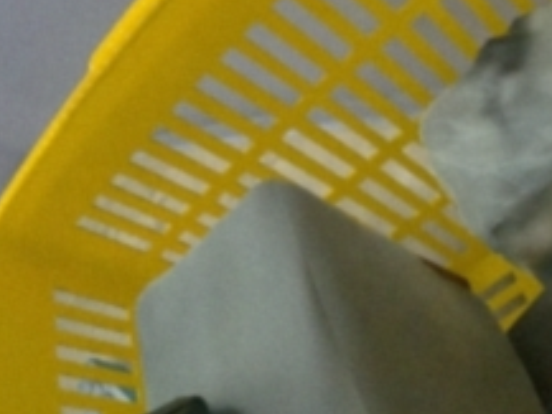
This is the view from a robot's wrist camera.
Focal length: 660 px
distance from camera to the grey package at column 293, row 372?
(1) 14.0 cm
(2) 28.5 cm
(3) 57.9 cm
(1) 14.0 cm
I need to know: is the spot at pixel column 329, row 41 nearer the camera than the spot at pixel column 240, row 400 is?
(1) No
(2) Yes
(1) No
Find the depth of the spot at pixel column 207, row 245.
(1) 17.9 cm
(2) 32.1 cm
(1) 17.9 cm
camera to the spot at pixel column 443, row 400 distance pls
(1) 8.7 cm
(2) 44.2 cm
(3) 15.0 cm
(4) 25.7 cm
(3) 15.0 cm
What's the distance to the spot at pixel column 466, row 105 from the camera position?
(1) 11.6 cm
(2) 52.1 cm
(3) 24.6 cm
(3) 24.6 cm
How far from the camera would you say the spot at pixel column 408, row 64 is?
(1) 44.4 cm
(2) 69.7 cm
(1) 44.4 cm
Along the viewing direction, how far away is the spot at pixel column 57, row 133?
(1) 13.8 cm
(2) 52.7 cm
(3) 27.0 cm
(3) 27.0 cm
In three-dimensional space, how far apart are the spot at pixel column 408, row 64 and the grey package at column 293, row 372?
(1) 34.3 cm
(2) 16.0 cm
(1) 34.3 cm
